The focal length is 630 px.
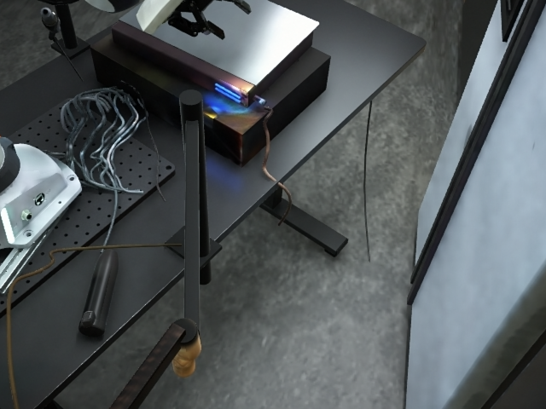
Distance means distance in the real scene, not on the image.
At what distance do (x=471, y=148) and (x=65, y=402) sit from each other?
1258 mm

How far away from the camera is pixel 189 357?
0.651 m

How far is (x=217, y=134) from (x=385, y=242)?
42.37 inches

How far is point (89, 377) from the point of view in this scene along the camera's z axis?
5.866 ft

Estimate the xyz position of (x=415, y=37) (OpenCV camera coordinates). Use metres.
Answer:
(0.348, -0.408, 1.532)

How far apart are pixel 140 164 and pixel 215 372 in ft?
2.713

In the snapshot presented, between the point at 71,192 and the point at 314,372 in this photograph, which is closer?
the point at 71,192

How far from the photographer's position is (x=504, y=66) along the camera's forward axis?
1238mm

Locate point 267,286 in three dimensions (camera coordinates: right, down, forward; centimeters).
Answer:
(-1.8, 26.1, 200.5)

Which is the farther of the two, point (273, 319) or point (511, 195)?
point (273, 319)

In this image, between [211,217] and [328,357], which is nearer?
[211,217]

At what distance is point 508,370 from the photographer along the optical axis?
3.552ft

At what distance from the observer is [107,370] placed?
1.803m

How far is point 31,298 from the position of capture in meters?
1.038

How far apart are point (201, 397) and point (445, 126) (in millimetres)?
1444

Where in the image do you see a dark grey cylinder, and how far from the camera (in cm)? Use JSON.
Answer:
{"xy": [94, 303], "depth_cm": 99.3}

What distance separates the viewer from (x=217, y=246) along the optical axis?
110.8 cm

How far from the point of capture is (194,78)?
1.235m
